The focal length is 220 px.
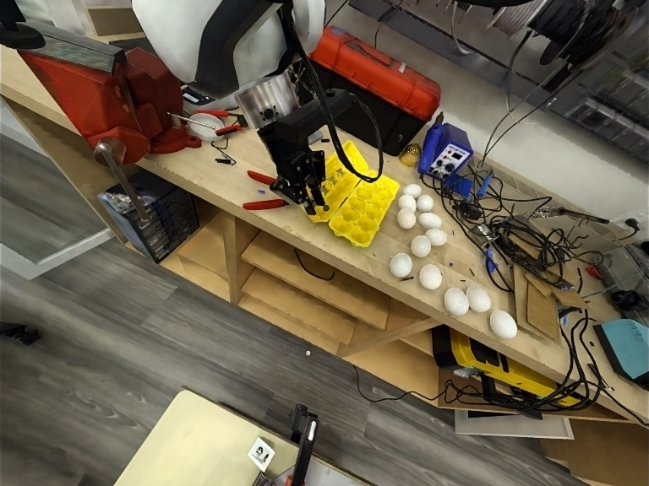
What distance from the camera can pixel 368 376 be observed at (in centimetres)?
123.7

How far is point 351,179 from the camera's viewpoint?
2.079 feet

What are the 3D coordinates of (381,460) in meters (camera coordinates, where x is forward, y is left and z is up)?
(1.047, -0.277, -1.057)

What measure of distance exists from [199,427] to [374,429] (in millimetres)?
1174

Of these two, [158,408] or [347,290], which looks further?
[158,408]

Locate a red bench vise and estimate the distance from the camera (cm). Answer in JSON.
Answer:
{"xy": [131, 103], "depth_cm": 38.5}

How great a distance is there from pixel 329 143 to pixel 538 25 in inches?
22.55

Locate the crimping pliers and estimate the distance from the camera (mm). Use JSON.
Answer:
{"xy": [224, 131], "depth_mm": 555}

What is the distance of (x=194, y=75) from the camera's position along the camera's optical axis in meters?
0.188

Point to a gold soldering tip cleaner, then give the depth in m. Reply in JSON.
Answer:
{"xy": [411, 155], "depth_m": 0.770}

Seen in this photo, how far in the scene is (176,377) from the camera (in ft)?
3.225

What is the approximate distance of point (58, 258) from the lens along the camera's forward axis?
977mm

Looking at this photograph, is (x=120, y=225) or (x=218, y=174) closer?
(x=218, y=174)

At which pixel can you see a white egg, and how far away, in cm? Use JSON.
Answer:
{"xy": [480, 298], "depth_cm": 48.1}

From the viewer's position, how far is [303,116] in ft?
0.906

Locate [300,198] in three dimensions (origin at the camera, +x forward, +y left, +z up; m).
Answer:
(0.402, 0.045, 0.083)

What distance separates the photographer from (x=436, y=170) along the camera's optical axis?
0.776 metres

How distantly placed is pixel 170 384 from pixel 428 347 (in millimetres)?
1110

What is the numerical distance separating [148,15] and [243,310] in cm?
124.5

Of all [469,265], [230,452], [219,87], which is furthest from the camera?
[469,265]

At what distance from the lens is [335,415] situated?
1.089 meters
